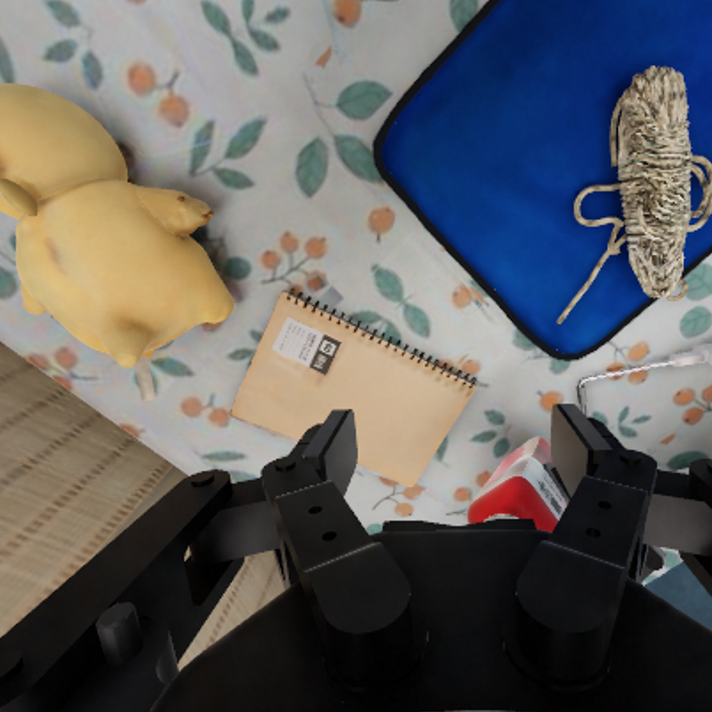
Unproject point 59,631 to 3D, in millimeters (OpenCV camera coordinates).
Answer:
(-42, 41, 73)

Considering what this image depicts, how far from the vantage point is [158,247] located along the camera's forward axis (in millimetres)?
347

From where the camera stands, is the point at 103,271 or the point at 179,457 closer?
the point at 103,271

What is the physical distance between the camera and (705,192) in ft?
0.941

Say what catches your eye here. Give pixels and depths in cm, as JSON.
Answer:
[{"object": "blue cloth", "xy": [528, 52], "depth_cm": 30.6}, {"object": "yellow plush toy", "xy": [96, 247], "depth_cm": 32.4}, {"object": "brown spiral notebook", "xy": [394, 386], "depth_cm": 42.6}]

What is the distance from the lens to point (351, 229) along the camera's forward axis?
384 mm

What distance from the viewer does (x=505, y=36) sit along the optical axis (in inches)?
12.03

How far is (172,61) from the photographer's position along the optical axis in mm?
361

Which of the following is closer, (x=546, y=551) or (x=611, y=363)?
(x=546, y=551)

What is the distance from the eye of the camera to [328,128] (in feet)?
1.170

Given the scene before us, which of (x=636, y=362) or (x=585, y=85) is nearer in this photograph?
(x=585, y=85)

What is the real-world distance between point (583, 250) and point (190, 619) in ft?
1.247

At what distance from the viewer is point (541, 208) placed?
0.344 meters

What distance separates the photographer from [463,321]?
1.299 feet

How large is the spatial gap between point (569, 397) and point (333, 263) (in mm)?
270

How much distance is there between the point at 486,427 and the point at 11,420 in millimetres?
631

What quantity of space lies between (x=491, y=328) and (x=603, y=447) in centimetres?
30.3

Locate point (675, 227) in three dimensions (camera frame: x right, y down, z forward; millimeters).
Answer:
(244, -98, 281)
